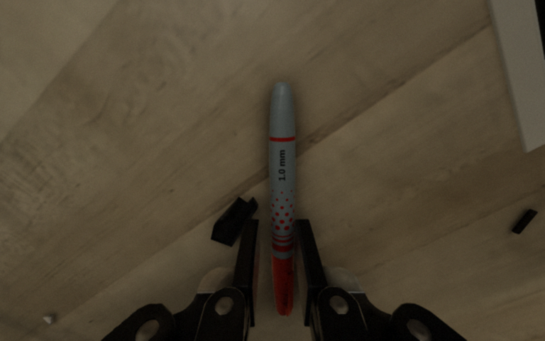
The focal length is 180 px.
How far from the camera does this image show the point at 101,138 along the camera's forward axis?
0.09 metres

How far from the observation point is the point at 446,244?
110mm

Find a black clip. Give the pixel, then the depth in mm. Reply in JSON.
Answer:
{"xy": [234, 216], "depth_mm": 98}

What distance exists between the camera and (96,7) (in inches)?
2.81

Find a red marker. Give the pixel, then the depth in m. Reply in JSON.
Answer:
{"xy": [279, 228], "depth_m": 0.092}

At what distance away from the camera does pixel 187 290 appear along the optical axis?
0.13 meters

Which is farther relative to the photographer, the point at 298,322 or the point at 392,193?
the point at 298,322

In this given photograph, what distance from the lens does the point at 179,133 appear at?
0.09 meters

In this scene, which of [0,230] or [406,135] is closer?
[406,135]

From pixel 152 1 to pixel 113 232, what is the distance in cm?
11.9

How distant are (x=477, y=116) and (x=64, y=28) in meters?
0.18

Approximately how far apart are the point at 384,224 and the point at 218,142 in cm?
10.2

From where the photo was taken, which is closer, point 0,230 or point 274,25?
point 274,25

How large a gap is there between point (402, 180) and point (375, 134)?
30 mm

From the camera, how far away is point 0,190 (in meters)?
0.10

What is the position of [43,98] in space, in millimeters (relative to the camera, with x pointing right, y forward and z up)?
(-104, 83, 33)

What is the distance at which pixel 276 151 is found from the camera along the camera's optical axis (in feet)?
0.26

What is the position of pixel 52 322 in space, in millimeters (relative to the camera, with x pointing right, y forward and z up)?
(-167, 139, -115)

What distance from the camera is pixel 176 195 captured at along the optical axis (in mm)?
100

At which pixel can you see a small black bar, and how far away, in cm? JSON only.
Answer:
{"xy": [519, 227], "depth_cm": 10.2}
